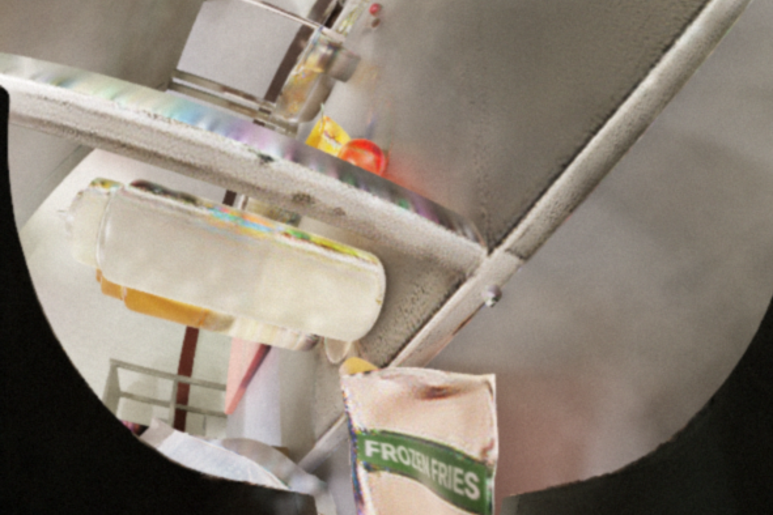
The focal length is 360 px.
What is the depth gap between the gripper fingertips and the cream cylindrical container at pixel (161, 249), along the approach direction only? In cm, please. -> The forward distance from the fingertips along the gripper's axis to the cream cylindrical container at pixel (161, 249) is 9.1cm.
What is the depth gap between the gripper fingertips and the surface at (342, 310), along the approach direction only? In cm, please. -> The forward distance from the fingertips along the gripper's axis to the surface at (342, 310) is 15.3cm.
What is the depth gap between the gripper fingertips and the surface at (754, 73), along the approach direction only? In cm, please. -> The forward distance from the fingertips along the gripper's axis to the surface at (754, 73) is 1.8cm.
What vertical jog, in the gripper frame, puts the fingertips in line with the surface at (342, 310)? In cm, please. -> The up/down offset of the surface at (342, 310) from the tool axis, in the end effector's frame, is 2.4cm up.
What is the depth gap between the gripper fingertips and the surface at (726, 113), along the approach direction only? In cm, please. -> The forward distance from the fingertips along the gripper's axis to the surface at (726, 113) is 2.8cm.
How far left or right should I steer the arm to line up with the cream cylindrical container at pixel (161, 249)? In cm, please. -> The left-right offset of the cream cylindrical container at pixel (161, 249) with respect to the end effector is 14.5cm left.
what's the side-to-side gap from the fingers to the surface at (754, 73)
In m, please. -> The lateral offset of the surface at (754, 73) from the gripper fingertips is 0.149m right.
